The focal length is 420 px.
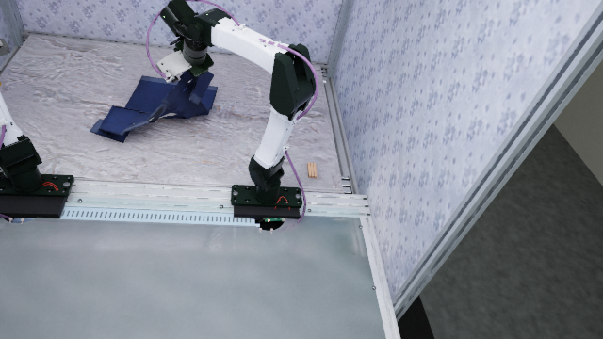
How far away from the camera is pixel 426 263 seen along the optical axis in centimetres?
88.6

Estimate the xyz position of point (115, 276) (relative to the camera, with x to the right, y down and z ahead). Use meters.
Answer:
(-0.429, 0.247, 0.962)

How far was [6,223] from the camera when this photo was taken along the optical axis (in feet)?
3.30

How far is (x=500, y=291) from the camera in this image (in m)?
2.06

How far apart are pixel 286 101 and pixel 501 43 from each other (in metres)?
0.41

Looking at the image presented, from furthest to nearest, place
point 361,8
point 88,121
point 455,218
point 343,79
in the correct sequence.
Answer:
point 343,79
point 361,8
point 88,121
point 455,218

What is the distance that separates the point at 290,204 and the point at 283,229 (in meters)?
0.07

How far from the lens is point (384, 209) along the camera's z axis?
1.13 meters

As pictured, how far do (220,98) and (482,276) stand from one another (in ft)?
5.15

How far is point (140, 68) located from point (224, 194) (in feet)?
2.19

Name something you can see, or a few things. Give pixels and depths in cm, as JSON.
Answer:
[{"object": "dark blue cloth", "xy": [151, 98], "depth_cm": 141.3}]

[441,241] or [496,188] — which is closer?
[496,188]

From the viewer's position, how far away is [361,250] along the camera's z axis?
1133mm

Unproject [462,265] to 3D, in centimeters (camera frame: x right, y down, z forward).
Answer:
(82.2, 48.9, 213.7)

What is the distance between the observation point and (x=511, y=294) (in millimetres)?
2064

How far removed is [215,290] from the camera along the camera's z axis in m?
0.98

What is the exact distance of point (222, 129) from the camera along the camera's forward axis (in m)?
1.38

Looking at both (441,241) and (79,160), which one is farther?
(79,160)
